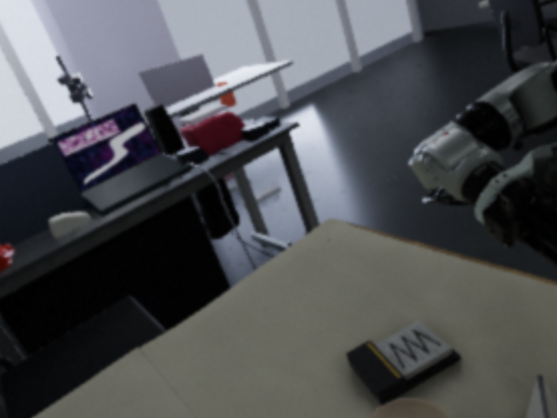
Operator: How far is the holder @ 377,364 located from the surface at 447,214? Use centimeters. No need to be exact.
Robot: 192
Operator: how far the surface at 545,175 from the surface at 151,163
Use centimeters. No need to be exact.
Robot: 155
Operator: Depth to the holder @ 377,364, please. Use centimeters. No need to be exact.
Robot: 51
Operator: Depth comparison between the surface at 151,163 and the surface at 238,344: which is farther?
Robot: surface at 151,163
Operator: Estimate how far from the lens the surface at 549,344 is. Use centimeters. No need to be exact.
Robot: 49
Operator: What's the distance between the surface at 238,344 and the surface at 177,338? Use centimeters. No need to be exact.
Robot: 11
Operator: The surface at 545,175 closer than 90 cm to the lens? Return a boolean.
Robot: true
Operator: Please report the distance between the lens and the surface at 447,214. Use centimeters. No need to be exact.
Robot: 229
